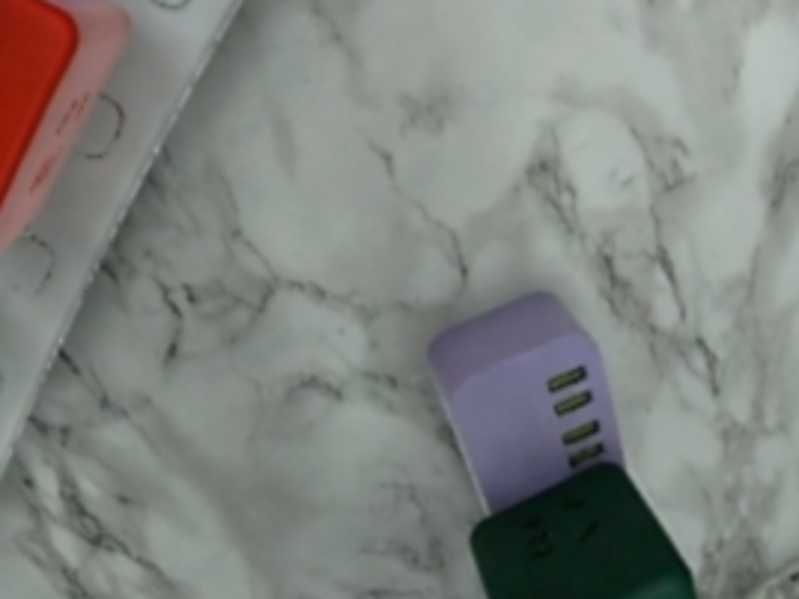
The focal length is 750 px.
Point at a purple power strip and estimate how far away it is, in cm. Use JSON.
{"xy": [532, 421], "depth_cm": 21.9}
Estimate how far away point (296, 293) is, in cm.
23.0
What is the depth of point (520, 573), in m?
0.203
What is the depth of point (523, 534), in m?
0.215
